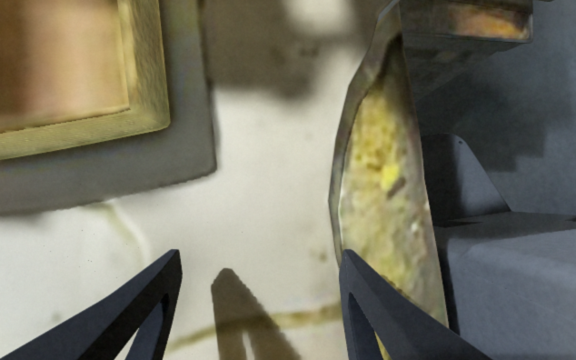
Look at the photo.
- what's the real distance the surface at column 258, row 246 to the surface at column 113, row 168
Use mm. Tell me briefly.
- Approximately 71 mm.
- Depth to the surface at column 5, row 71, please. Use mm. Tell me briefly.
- Maybe 94 mm.
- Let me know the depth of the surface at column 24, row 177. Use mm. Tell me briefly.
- I'd estimate 130 mm.
